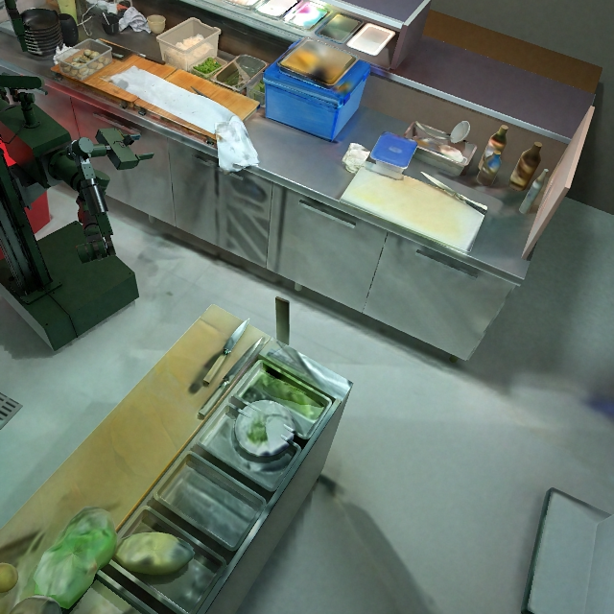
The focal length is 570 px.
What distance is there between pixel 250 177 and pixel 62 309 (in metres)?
1.096

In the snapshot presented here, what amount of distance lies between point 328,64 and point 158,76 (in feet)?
2.890

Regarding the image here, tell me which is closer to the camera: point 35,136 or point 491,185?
point 35,136

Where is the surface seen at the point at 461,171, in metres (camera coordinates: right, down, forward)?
(0.754, -0.660, 2.756)

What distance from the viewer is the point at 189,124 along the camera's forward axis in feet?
8.793

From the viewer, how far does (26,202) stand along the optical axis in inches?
92.27

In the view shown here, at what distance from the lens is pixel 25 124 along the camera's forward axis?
2.200 m

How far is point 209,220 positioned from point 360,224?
92.1 centimetres

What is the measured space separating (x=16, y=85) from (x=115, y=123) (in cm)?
77.2

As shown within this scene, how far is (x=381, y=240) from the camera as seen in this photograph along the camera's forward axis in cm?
261.6

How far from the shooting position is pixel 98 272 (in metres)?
2.859

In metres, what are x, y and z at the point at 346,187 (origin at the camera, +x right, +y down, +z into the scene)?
(0.182, -0.546, 2.587)

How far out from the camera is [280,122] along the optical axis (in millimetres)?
2817

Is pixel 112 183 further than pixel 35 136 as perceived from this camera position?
Yes

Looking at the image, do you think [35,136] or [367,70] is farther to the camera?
[367,70]

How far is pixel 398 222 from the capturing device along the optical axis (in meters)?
2.460

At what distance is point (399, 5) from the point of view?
2.781m
